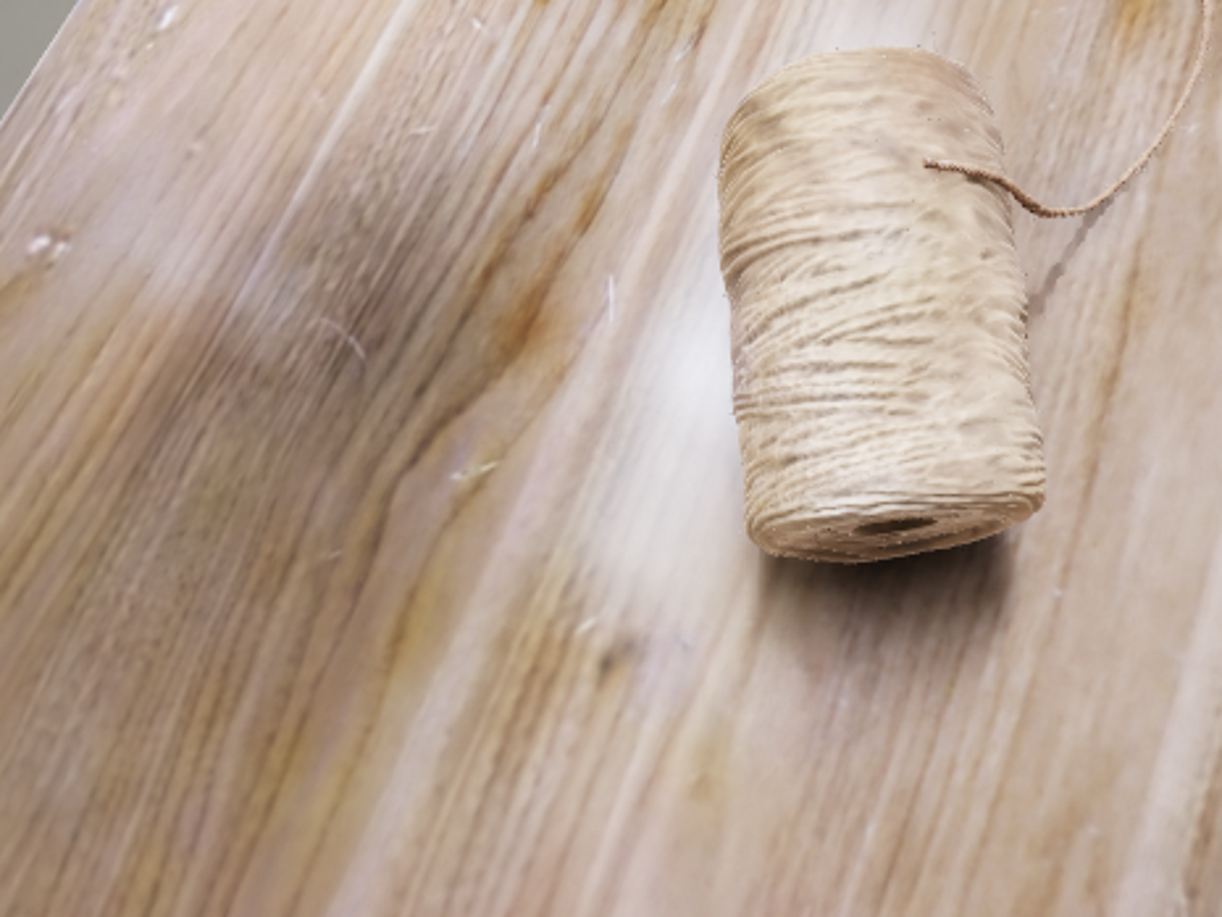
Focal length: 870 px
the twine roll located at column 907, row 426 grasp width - 2.5 inches
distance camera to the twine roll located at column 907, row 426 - 6.5 inches
